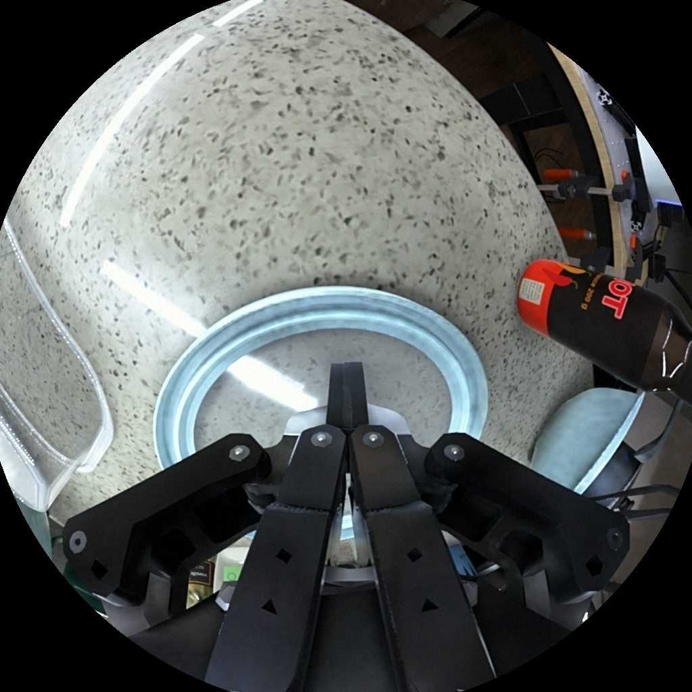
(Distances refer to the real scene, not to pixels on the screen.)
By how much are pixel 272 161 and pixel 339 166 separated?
26mm

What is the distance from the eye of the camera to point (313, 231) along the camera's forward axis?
0.088m

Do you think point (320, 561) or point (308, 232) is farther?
point (308, 232)

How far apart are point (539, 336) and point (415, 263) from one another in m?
0.121

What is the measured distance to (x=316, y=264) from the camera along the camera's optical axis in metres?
0.093

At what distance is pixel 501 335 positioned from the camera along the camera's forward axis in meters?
0.132

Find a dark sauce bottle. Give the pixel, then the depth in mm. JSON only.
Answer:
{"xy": [582, 313], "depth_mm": 79}

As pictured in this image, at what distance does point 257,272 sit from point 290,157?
0.154 ft

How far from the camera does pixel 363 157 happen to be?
0.260 ft

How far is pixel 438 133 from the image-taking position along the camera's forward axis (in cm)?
7.9

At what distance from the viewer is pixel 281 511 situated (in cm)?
3.5

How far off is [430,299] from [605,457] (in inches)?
14.15

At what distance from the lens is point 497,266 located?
0.113 metres

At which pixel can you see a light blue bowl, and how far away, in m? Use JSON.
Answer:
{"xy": [579, 448], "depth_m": 0.136}

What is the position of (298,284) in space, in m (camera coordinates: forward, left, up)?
(0.095, 0.019, 0.024)

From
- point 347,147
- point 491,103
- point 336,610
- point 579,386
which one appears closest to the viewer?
point 336,610

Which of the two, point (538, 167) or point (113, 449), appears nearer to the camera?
point (113, 449)

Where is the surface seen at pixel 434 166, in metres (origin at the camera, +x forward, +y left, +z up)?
(0.086, -0.039, 0.079)

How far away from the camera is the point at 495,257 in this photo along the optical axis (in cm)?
11.0
